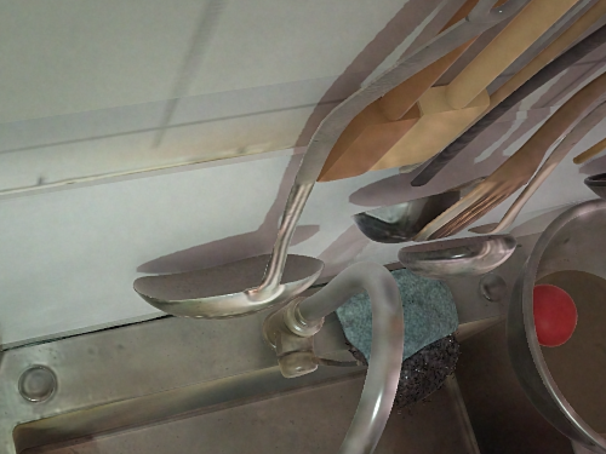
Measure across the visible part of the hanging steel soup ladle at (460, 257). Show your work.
Physical size ~ 8.3 cm
Edge pixels: (403, 266), (513, 250)
Size in pixels = sqrt((513 - 403)**2 + (266 - 250)**2) = 111 px
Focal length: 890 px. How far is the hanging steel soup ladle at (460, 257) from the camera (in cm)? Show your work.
Depth = focal length * physical size / size in pixels = 890 * 8.3 / 111 = 66.5 cm
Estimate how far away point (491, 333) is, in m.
1.122
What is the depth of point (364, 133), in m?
0.512
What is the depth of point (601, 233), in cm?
104.7
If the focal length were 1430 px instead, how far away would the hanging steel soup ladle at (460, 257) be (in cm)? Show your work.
Depth = focal length * physical size / size in pixels = 1430 * 8.3 / 111 = 106.9 cm
